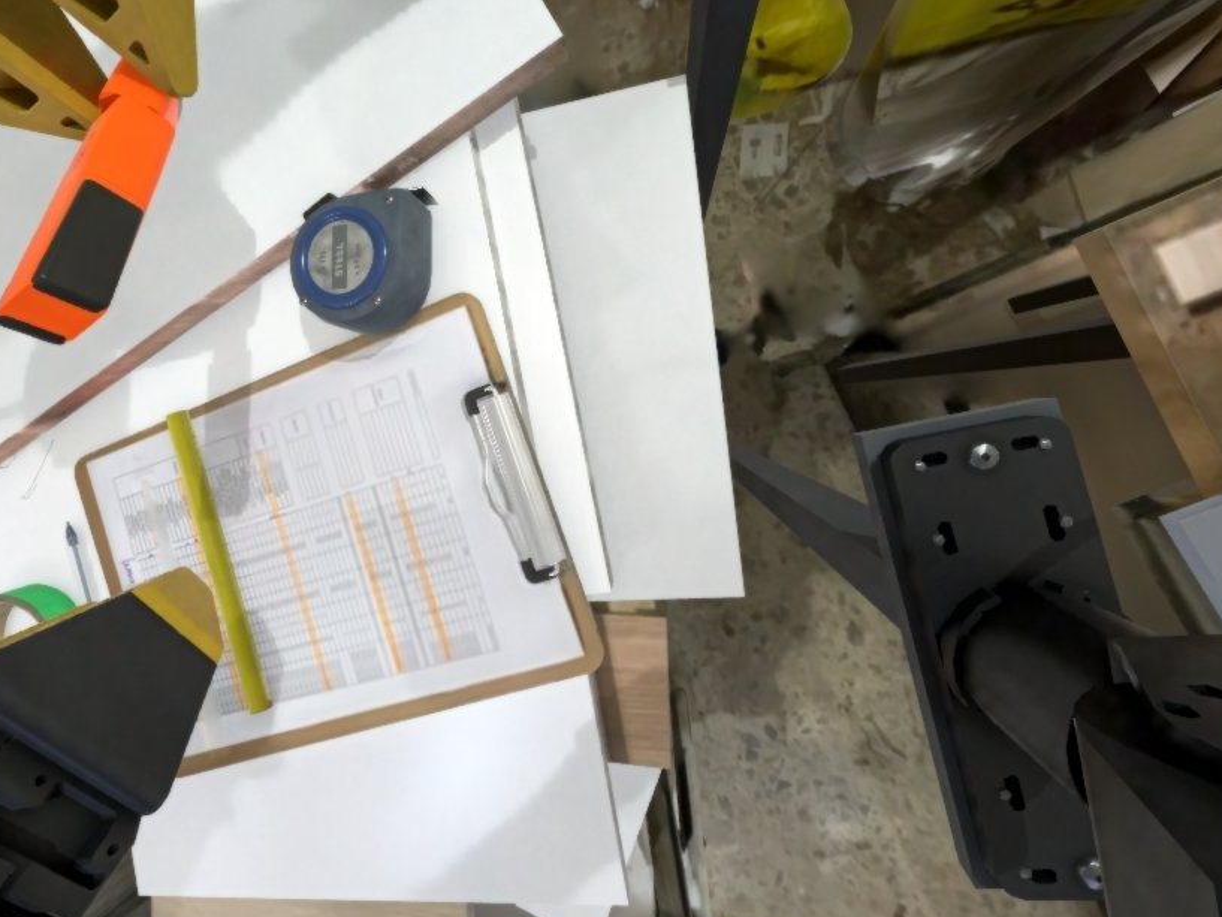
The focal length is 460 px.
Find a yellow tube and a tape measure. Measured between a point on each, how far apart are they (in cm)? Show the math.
Yellow tube: at (201, 512), depth ≈ 29.5 cm
Tape measure: at (374, 287), depth ≈ 23.4 cm
Difference across the image ≈ 18.9 cm
Depth difference = 29.5 − 23.4 = 6.1 cm
Total distance = √(difference across the image² + depth difference²) = √(18.9² + 6.1²) = 19.9 cm
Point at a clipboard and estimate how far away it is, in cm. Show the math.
Pixel: (335, 563)
Opposite edges: (269, 374), (393, 723)
Size in the image = √((393 − 269)² + (723 − 374)²) = 370 px
Real size ≈ 23.0 cm
Distance from the camera = focal length × real size ÷ size in the image = 460 × 23.0 ÷ 370 = 28.6 cm
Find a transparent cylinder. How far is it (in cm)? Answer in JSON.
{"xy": [975, 53], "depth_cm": 73.6}
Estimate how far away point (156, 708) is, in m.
0.130
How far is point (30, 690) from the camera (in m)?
0.110
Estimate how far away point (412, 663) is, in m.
0.275
